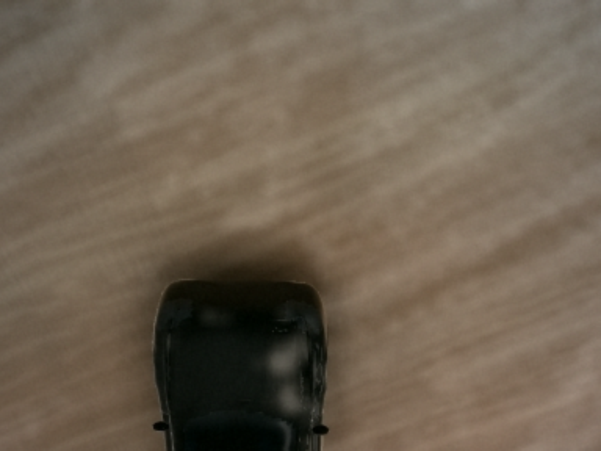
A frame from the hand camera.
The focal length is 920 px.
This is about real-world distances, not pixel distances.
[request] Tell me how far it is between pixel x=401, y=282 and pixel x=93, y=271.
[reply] 5 cm
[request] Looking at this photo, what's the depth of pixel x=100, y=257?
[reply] 15 cm
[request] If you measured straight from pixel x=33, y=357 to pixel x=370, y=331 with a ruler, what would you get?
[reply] 6 cm
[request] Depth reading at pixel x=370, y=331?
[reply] 16 cm
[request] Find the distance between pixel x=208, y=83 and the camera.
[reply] 13 cm
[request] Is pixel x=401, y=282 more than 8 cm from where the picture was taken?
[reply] Yes
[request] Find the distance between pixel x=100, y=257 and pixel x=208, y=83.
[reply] 4 cm
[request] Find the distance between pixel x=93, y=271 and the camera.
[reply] 15 cm
